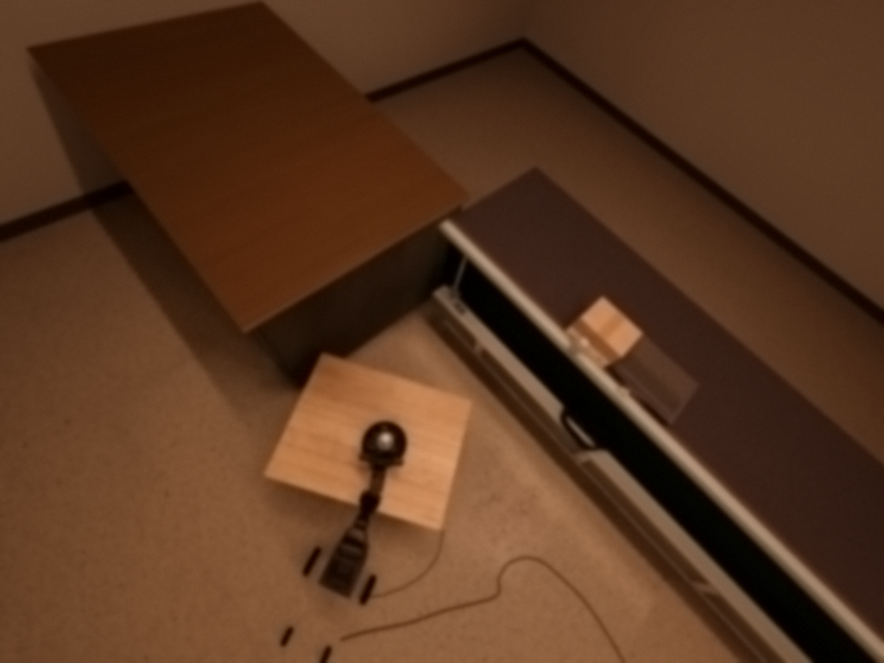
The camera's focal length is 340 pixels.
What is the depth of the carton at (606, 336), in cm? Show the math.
Real size: about 23.1 cm
Edge pixels: (583, 313), (624, 353)
Size in the image = sqrt((624 - 583)^2 + (353 - 313)^2) = 57 px
Depth = focal length * real size / size in the image = 340 * 23.1 / 57 = 137.8 cm
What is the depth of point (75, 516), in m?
1.665
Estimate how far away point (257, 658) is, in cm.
156.8
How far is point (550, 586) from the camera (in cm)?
188.1
